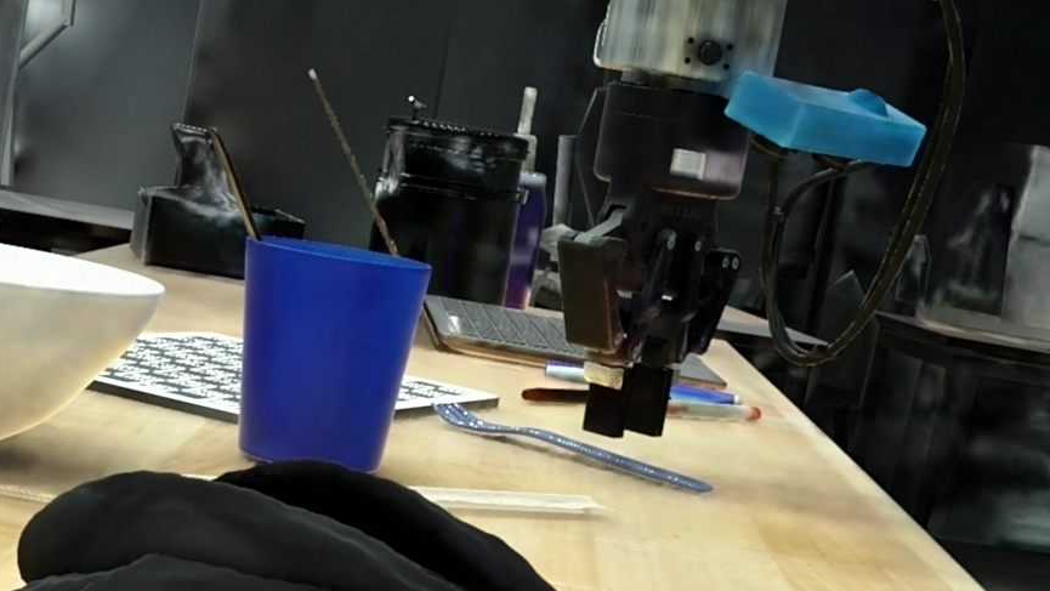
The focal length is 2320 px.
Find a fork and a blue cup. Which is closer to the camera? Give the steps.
Fork: pixel (668, 477), depth ≈ 117.0 cm
Blue cup: pixel (298, 382), depth ≈ 99.7 cm
Depths: 99.7 < 117.0
Closer: blue cup
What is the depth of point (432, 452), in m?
1.149
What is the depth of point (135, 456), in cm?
97.7
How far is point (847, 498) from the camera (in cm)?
124.9
